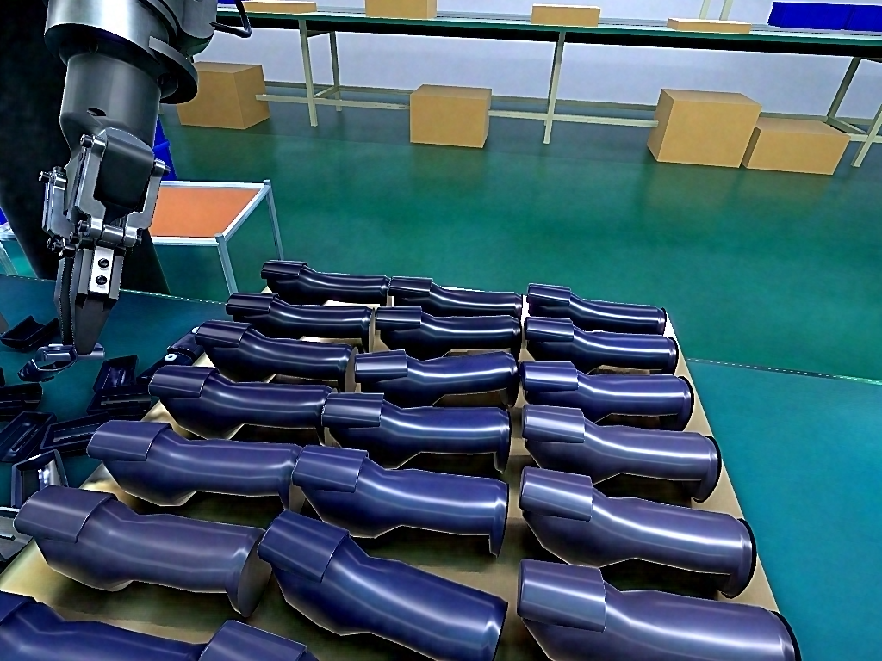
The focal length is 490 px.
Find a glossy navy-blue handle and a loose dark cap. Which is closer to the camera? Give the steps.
Glossy navy-blue handle: at (437, 619), depth ≈ 16.3 cm
Loose dark cap: at (40, 374), depth ≈ 26.3 cm
Comparison: 16.3 < 26.3
Closer to the camera: glossy navy-blue handle
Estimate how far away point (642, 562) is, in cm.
21.6
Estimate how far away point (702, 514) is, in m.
0.198
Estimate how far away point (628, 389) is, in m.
0.258
